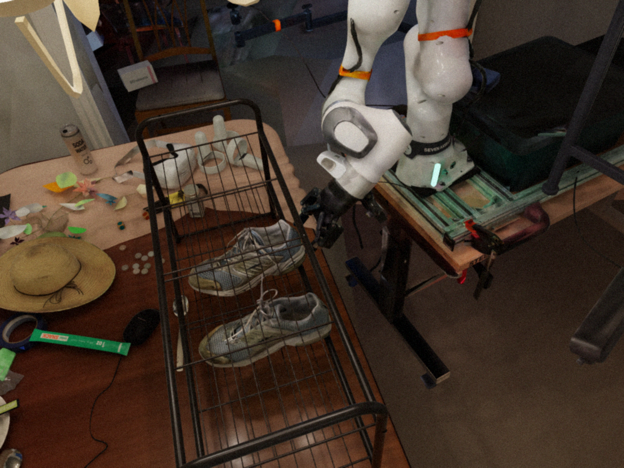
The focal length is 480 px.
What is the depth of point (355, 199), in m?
1.01
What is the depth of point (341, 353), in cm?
111.6
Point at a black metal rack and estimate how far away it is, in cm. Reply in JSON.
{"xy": [373, 455], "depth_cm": 76.7}
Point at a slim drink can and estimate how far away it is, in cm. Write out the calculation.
Location: (79, 153)
Edges: (66, 124), (91, 174)
Apparent size = sqrt((91 - 66)^2 + (174 - 124)^2) = 56 px
Real size: about 17.4 cm
Depth = focal length * real size / apparent size = 480 * 17.4 / 56 = 149.1 cm
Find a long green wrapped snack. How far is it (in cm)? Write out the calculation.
Location: (99, 345)
Edges: (31, 334), (128, 349)
Apparent size = sqrt((128 - 31)^2 + (349 - 334)^2) = 98 px
Real size: about 23.5 cm
Depth = focal length * real size / apparent size = 480 * 23.5 / 98 = 115.1 cm
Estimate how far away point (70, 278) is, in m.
1.22
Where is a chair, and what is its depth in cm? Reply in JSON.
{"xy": [185, 87], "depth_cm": 257.0}
